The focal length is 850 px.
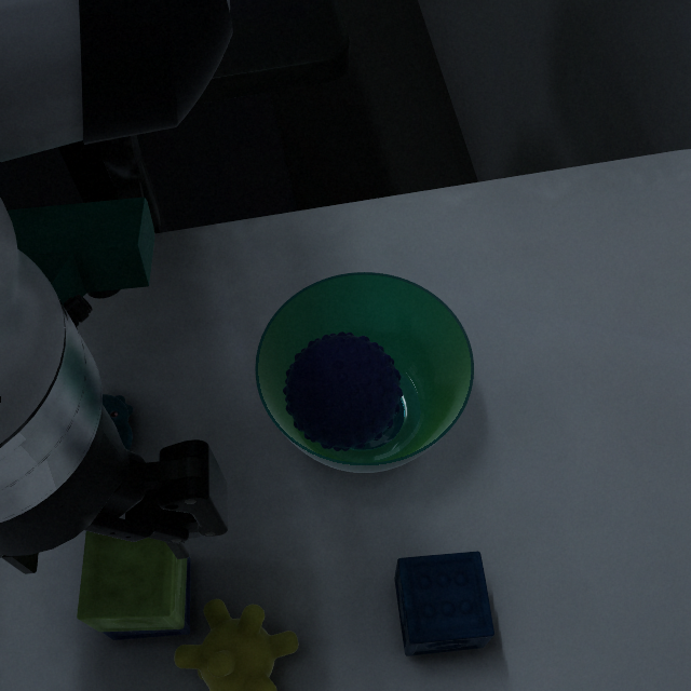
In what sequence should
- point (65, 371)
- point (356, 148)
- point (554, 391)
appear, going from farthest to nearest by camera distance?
point (356, 148)
point (554, 391)
point (65, 371)

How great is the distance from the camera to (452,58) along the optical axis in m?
1.757

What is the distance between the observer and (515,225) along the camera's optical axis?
750mm

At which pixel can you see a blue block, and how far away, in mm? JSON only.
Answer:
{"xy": [439, 600], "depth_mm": 540}

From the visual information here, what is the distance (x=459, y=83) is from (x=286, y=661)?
141.2cm

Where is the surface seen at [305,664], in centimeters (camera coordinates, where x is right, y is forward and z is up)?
(-2.7, 57.4, -21.6)

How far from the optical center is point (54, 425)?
272 mm

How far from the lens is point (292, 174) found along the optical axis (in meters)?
1.738

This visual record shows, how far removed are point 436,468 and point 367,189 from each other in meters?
1.150

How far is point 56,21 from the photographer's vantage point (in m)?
0.239

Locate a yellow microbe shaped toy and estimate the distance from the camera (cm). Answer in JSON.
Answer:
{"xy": [249, 659], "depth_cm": 52.5}

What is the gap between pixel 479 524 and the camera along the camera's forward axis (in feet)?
2.032

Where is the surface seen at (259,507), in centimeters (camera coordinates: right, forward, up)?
(-6.4, 62.8, -12.0)

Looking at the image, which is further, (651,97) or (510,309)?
(651,97)

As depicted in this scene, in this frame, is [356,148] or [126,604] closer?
[126,604]

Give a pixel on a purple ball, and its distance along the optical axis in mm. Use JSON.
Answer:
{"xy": [338, 383], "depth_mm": 581}

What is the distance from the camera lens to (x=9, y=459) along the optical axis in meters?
0.261

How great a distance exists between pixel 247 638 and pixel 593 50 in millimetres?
852

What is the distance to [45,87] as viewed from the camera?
25.0 centimetres

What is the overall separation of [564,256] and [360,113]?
1172mm
